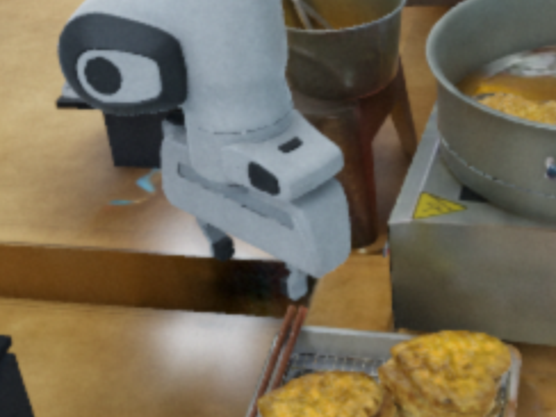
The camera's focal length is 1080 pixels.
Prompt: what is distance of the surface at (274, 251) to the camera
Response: About 0.90 m.

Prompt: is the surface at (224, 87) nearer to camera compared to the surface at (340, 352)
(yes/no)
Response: Yes.

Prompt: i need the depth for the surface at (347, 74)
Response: About 1.45 m.

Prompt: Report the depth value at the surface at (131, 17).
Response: About 0.82 m.

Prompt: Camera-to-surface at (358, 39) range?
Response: About 1.43 m.

